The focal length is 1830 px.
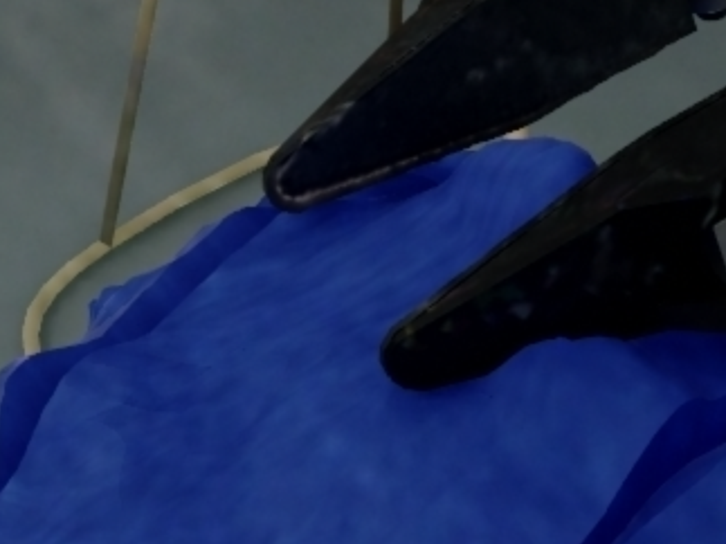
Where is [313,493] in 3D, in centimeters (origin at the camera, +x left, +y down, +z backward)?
(0.5, 2.4, -20.1)

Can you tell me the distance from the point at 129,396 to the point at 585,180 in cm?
5.8

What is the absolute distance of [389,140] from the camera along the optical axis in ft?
0.77

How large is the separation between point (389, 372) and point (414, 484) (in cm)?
1.3

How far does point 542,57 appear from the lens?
236mm

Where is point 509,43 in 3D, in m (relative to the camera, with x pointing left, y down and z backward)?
(-0.018, -0.029, -0.232)

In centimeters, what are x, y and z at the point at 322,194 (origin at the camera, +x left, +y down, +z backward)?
(0.5, -1.0, -23.4)

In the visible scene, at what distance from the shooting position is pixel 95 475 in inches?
8.20

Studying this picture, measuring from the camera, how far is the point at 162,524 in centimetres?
20.5

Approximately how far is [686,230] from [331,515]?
0.05 meters

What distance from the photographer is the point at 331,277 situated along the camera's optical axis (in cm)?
22.6

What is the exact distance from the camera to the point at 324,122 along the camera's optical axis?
0.23 metres

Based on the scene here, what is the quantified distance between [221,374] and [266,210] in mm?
43

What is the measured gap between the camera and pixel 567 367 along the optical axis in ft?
0.66

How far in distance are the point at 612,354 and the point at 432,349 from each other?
0.064 ft

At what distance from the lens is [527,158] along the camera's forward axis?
8.22 inches

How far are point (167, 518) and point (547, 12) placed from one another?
80 millimetres

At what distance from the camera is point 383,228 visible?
0.23 metres
